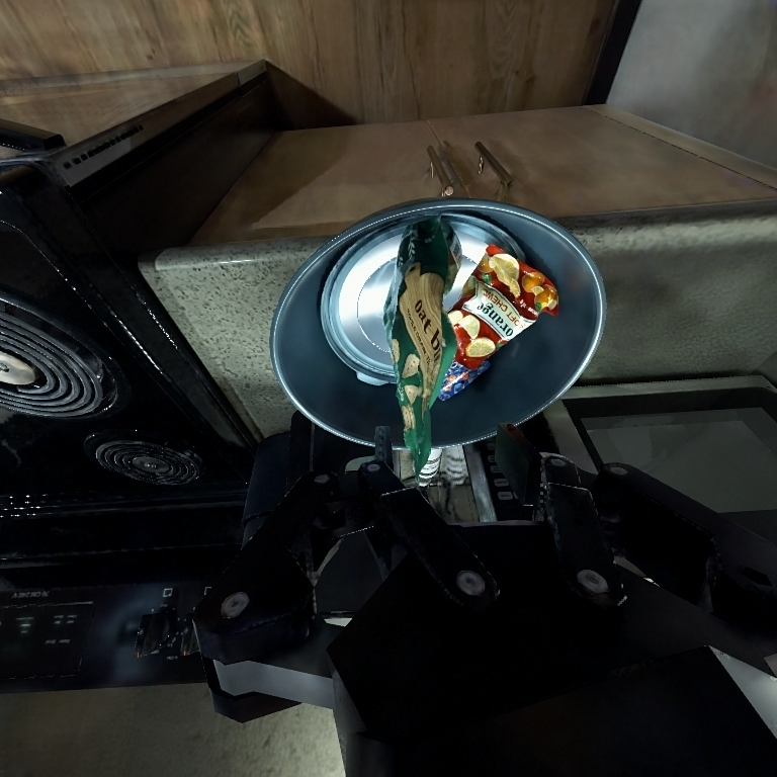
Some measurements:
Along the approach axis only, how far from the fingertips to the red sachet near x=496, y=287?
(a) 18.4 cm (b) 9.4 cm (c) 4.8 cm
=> a
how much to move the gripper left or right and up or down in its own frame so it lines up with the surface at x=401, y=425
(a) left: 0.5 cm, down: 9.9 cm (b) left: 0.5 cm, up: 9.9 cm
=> a
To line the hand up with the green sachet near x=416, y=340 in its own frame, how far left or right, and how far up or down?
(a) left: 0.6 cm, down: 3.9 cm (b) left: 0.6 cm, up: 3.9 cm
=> b
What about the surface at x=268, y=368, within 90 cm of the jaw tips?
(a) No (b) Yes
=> b
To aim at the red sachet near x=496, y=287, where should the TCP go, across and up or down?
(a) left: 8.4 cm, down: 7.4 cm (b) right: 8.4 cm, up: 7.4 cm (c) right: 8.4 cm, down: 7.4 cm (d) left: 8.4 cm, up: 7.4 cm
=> b
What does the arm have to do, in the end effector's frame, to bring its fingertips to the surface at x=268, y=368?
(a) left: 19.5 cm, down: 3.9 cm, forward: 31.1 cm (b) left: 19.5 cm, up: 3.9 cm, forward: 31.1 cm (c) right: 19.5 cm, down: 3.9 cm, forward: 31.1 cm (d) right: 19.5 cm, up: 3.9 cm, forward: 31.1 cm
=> a
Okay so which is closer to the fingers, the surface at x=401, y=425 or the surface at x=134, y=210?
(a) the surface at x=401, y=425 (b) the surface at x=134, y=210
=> a
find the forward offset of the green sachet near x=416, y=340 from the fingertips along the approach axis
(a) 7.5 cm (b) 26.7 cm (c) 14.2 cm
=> a
